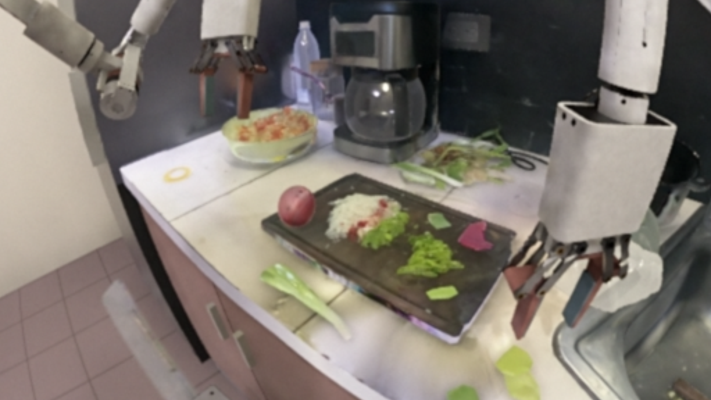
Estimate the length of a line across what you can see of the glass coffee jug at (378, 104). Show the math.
Physical size ≈ 16.5 cm
Endpoints: (344, 104), (425, 104)
Size in pixels = 425 − 344 = 81 px
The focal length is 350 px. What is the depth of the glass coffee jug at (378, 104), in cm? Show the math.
Distance from the camera = focal length × physical size / size in pixels = 350 × 16.5 / 81 = 71.3 cm
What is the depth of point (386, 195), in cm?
55.2
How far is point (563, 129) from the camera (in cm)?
18.1
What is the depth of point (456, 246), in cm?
42.7
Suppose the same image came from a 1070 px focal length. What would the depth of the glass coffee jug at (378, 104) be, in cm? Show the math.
Distance from the camera = focal length × physical size / size in pixels = 1070 × 16.5 / 81 = 218.0 cm
